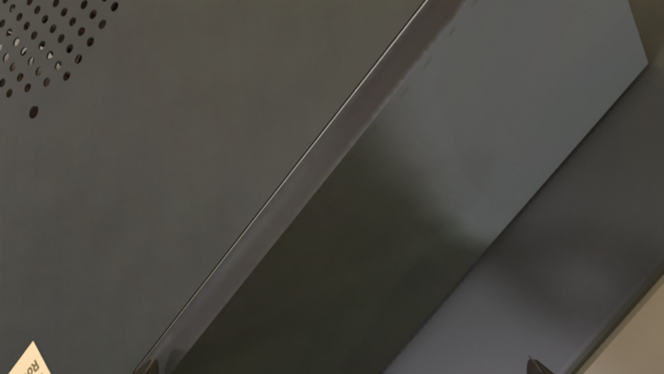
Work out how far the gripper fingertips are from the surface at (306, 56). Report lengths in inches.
about 3.3 in

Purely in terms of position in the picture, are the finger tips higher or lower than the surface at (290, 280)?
lower

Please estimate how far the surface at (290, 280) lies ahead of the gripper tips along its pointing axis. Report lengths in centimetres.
about 0.8 cm

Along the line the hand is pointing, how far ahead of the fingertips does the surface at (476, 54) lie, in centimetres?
about 1.8 cm

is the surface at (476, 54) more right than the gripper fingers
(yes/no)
yes

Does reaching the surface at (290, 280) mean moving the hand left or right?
left

